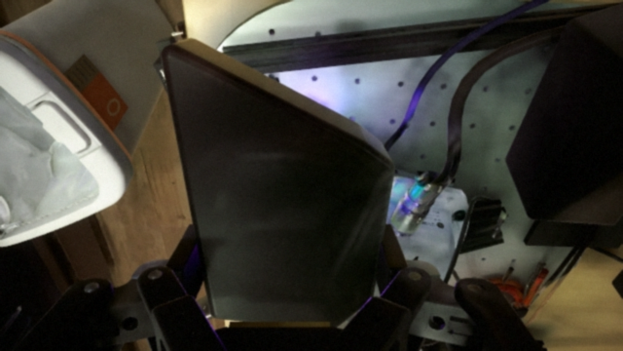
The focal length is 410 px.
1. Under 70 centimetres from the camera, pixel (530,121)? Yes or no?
yes
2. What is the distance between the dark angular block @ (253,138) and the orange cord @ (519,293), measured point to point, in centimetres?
53.4 centimetres
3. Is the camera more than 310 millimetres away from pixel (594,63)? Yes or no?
no
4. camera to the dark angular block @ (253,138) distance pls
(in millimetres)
145 millimetres
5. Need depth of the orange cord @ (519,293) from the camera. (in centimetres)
55.0 centimetres
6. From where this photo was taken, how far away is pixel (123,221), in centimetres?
152.4 centimetres
